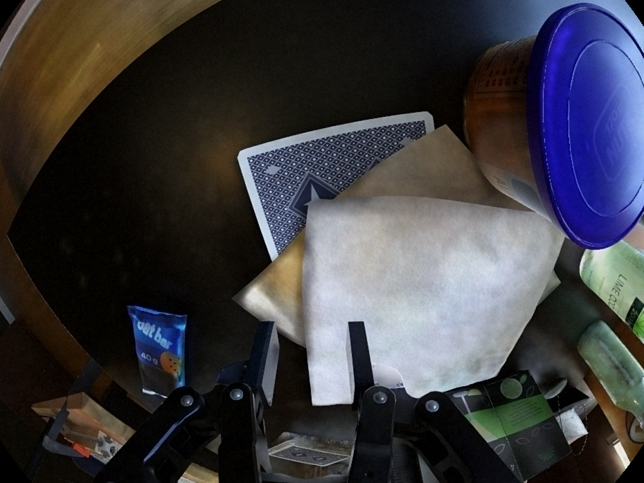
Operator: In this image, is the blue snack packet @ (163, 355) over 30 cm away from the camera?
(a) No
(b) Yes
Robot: a
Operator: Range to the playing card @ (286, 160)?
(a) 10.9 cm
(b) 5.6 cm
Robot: a
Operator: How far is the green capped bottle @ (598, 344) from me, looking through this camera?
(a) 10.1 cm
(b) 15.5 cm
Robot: b
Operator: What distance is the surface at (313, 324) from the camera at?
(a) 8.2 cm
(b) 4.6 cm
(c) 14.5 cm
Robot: c
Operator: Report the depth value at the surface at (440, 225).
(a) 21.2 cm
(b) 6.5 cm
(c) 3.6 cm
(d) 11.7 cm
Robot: d
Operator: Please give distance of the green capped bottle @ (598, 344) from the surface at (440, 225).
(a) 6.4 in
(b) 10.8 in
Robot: b
